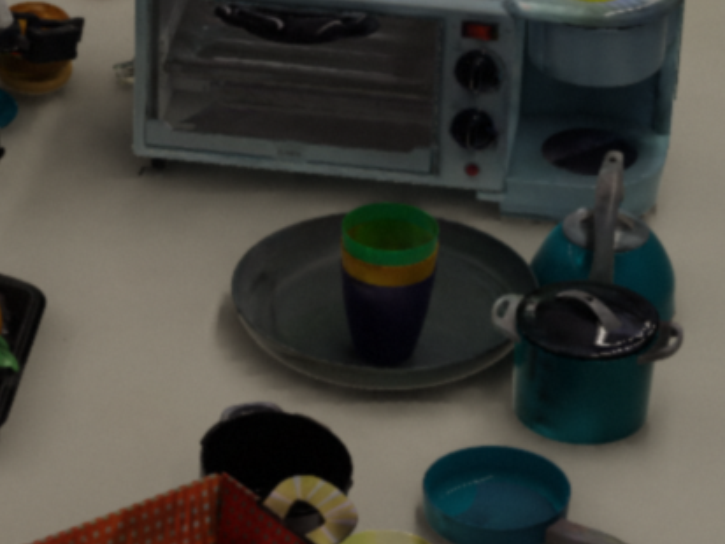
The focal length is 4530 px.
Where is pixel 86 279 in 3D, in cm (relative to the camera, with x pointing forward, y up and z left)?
(373.6, -0.7, 22.7)

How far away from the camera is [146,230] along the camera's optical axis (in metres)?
3.81

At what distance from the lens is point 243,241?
149.61 inches

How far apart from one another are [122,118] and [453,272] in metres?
0.39

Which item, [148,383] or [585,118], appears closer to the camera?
[148,383]

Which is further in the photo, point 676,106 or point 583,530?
point 676,106

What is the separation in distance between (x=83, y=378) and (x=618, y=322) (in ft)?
1.41

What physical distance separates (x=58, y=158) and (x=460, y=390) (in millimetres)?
491

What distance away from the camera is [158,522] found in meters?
3.29

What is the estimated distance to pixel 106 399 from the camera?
11.746 feet

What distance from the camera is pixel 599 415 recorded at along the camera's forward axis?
139.06 inches

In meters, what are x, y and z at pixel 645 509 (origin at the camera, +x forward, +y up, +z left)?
(3.475, -0.182, -0.217)

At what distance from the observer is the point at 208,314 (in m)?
3.70

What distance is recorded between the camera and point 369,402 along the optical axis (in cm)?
359.1

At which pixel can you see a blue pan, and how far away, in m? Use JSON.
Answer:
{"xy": [508, 508], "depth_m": 3.465}

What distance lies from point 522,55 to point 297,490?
0.71 m

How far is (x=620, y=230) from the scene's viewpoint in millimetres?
3680

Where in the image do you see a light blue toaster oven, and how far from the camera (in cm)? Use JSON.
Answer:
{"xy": [436, 18], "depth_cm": 375.0}

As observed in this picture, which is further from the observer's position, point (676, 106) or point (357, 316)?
point (676, 106)
